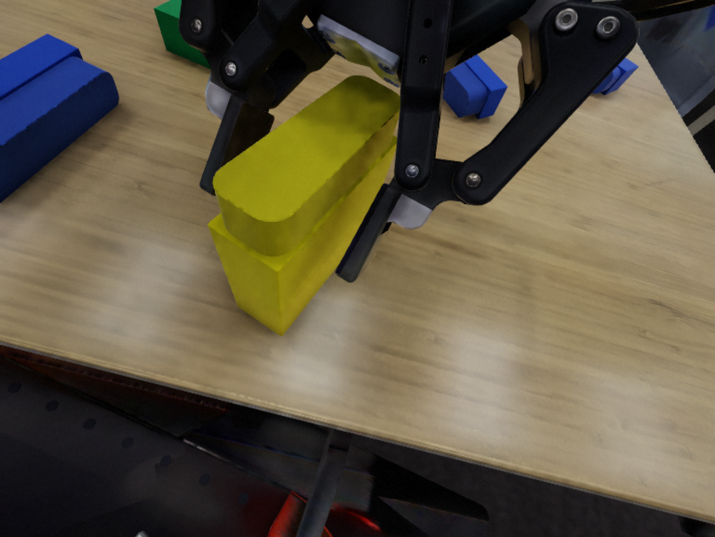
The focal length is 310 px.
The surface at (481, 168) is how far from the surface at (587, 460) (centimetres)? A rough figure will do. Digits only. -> 18
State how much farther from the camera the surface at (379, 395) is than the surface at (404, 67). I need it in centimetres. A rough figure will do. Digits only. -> 8
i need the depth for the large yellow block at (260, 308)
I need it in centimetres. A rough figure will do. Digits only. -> 15
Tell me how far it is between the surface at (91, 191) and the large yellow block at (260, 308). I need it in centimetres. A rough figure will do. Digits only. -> 14
